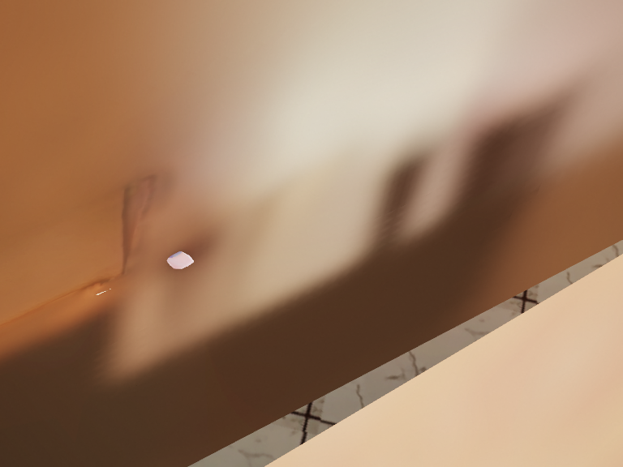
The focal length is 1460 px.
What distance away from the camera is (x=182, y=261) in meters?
2.74

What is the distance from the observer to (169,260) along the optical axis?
273.5 centimetres

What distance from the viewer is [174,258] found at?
273.3 centimetres

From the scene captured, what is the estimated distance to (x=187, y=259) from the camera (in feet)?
9.01
